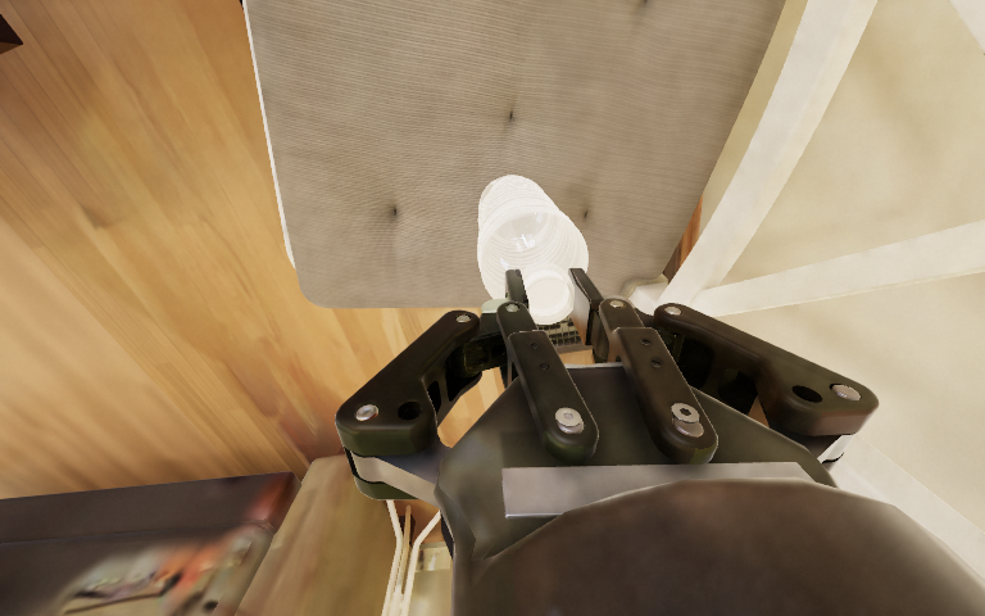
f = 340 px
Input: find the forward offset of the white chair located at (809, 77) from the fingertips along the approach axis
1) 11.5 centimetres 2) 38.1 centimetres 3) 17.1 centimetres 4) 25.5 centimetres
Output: 1
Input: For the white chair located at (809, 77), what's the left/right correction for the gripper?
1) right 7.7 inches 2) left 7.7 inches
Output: 1
